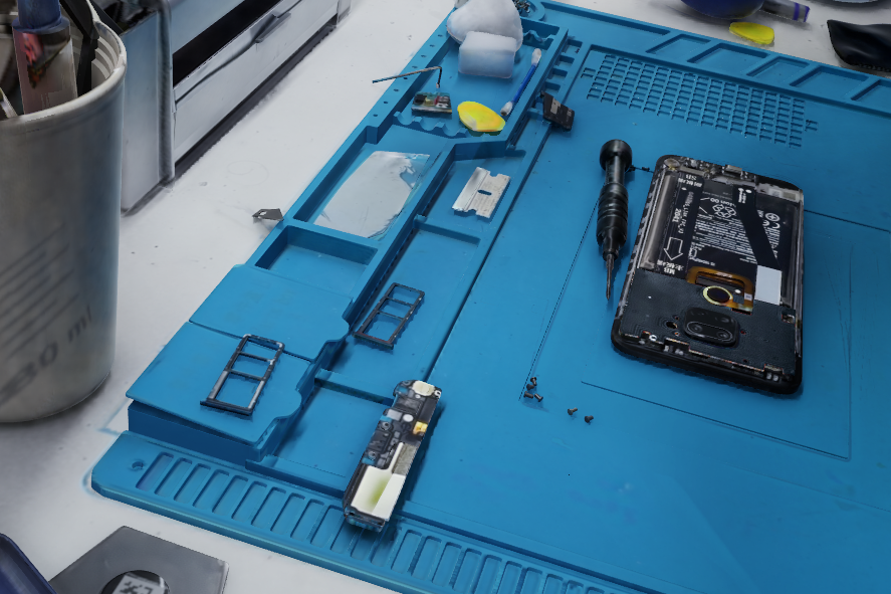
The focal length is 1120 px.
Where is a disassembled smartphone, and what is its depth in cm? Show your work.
Position in the image: (686, 300)
Edge pixels: (626, 300), (795, 344)
Span in pixels = √((795 − 626)² + (344 − 300)²) = 175 px
True span ≈ 6.8 cm
Depth = focal length × true span ÷ span in pixels = 1120 × 6.8 ÷ 175 = 43.5 cm
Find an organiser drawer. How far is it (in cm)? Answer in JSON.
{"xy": [276, 42], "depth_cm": 57.0}
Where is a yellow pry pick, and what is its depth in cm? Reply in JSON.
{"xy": [481, 123], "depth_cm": 57.0}
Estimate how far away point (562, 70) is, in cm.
63.3
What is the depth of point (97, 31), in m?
0.36
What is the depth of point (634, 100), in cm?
62.4
